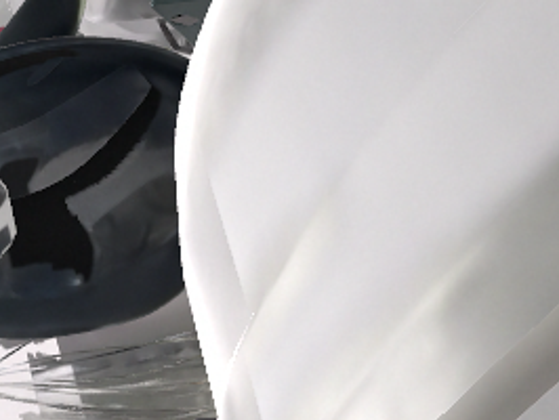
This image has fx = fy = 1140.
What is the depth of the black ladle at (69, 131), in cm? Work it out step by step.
Physical span ~ 3.0 cm
Endpoints: (57, 107), (86, 161)
Span in the image = sqrt((86 - 57)**2 + (161 - 107)**2) = 61 px
Depth = focal length * physical span / span in the image = 1140 * 3.0 / 61 = 56.1 cm
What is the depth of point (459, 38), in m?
0.09
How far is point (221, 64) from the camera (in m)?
0.12
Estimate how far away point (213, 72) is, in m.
0.12
